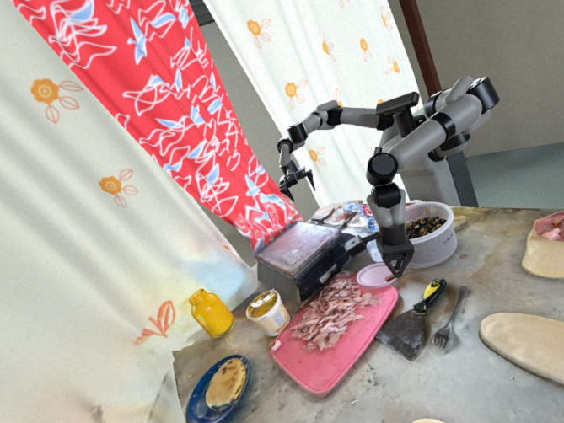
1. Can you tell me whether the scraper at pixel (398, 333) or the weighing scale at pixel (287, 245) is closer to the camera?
the scraper
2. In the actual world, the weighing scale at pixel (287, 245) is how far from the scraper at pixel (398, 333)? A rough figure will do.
51 cm
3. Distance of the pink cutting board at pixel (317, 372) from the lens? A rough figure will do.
60 cm
